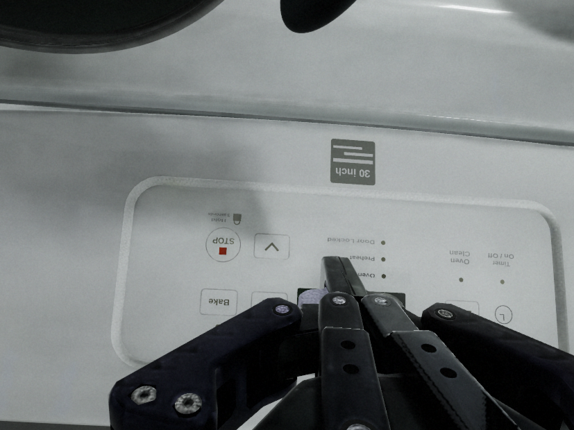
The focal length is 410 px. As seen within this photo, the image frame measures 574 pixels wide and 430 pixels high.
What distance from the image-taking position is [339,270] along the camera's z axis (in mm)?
155

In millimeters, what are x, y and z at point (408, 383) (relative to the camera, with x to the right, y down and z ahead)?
(28, 40, 96)

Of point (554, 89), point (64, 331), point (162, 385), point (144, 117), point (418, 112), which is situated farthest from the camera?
point (554, 89)

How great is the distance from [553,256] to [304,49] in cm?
20.0

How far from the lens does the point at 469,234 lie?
225mm

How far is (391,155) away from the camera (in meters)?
0.225

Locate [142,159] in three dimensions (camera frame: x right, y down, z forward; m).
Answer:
(-0.075, -0.029, 0.209)

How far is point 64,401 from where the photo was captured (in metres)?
0.186

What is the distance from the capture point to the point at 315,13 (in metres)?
0.178

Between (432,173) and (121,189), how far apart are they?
166 mm

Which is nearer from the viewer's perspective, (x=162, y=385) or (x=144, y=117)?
(x=162, y=385)

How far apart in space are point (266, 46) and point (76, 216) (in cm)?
16.8

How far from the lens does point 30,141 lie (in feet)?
0.670

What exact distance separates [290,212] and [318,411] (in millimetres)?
137

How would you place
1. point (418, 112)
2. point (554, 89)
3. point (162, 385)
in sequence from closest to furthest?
point (162, 385) < point (418, 112) < point (554, 89)

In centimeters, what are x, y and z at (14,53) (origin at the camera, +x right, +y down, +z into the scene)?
(-17.5, -10.4, 25.5)

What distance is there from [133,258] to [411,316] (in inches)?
5.41

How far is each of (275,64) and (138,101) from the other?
0.307 ft

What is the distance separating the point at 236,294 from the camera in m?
0.205

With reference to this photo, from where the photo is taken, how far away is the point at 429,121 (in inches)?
10.91

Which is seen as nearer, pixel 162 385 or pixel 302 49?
pixel 162 385

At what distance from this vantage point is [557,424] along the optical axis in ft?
0.358

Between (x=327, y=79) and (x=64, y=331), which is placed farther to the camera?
(x=327, y=79)
